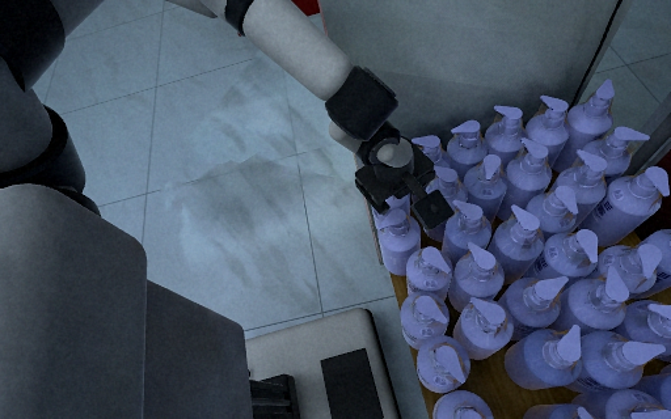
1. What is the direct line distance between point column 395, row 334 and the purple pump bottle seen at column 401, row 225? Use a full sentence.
The distance from point column 395, row 334 to the purple pump bottle seen at column 401, row 225 is 32.7 inches.
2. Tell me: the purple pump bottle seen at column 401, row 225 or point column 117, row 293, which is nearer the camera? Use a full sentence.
For the purple pump bottle seen at column 401, row 225 versus point column 117, row 293, closer to the camera is point column 117, row 293.
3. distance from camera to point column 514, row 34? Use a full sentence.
Seen from the camera, point column 514, row 34 lies at a depth of 24.2 inches.
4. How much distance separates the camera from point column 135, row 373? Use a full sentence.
Along the camera's viewing axis, point column 135, row 373 is 10.5 inches out.
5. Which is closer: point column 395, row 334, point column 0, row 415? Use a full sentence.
Between point column 395, row 334 and point column 0, row 415, the lens is nearest to point column 0, row 415.
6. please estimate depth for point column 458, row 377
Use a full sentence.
Point column 458, row 377 lies at roughly 20.2 inches from the camera.
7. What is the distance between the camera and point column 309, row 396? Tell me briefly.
The depth of point column 309, row 396 is 44.3 inches.
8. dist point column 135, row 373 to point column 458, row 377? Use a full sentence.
Point column 135, row 373 and point column 458, row 377 sit about 16.3 inches from each other.
